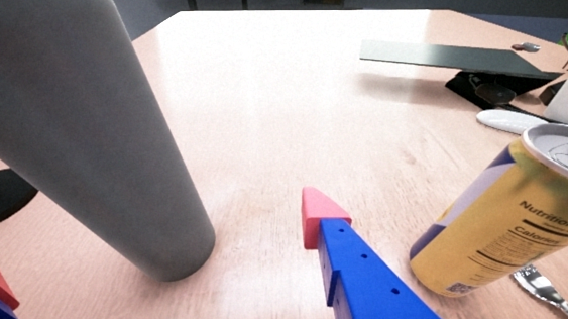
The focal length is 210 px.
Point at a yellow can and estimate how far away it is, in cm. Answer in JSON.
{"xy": [543, 188], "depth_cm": 10.1}
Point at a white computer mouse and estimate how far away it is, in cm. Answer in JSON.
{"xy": [513, 120], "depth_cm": 35.4}
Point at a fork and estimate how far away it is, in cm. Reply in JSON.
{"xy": [535, 283], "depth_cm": 19.4}
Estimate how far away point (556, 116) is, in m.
0.38
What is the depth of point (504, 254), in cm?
12.8
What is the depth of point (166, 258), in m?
0.17
